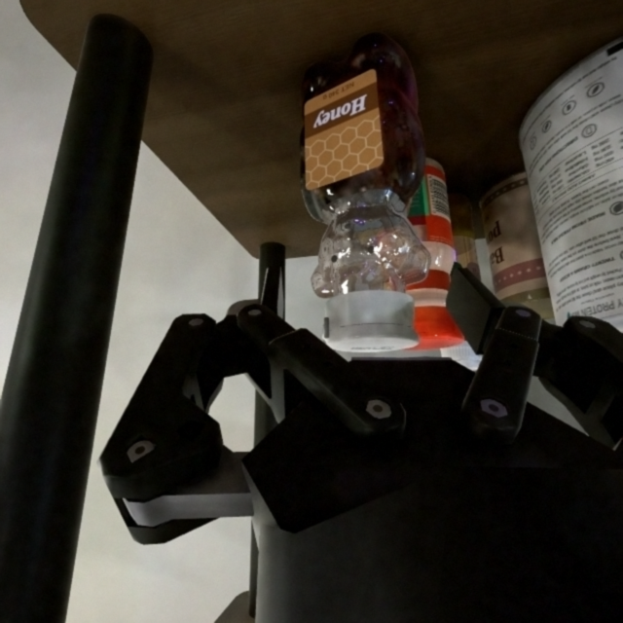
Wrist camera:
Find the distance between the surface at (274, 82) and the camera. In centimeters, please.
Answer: 19.1cm
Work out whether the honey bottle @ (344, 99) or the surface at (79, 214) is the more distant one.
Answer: the honey bottle @ (344, 99)
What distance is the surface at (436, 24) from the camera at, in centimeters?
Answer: 16.2cm
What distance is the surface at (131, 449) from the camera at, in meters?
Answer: 0.071m
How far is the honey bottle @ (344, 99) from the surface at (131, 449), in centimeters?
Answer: 16.6cm
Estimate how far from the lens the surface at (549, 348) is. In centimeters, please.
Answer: 11.6cm
